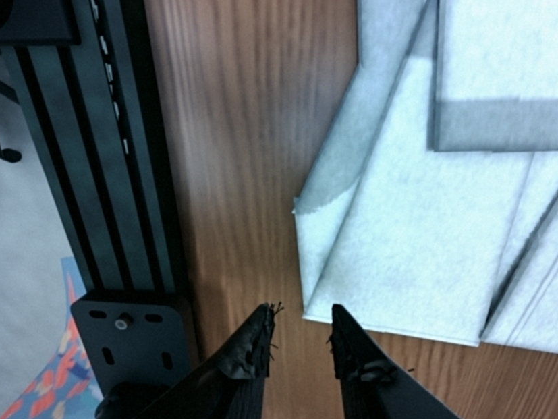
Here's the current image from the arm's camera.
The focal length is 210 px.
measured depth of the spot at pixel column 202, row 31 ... 4.0 inches
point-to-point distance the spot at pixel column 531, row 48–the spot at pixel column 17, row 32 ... 8.4 inches
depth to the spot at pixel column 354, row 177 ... 4.4 inches
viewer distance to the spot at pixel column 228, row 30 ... 4.0 inches
